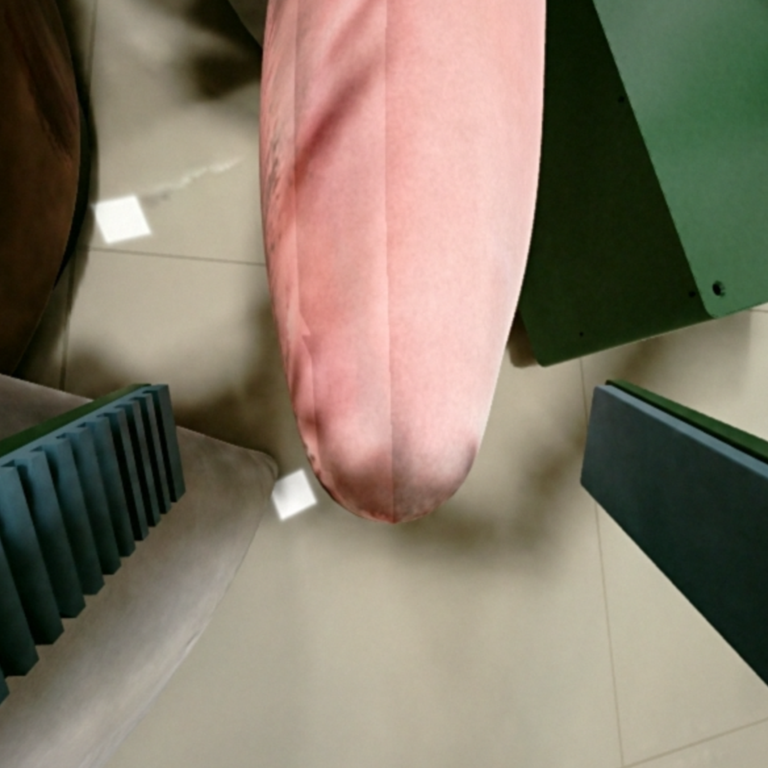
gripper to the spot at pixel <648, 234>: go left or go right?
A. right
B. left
A
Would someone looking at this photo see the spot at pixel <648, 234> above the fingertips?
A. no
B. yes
B
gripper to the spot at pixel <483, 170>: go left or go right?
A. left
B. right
B
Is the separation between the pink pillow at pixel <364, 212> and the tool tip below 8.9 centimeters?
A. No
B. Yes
B
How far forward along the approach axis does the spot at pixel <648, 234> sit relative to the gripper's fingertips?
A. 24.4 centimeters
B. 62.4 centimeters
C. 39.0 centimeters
A
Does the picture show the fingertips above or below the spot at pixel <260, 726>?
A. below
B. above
B
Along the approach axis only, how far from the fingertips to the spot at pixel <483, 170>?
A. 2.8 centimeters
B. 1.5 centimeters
A
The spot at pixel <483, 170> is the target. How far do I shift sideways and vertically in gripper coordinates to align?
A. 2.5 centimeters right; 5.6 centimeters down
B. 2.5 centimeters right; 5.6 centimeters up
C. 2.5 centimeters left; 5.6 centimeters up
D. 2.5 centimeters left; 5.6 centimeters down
B
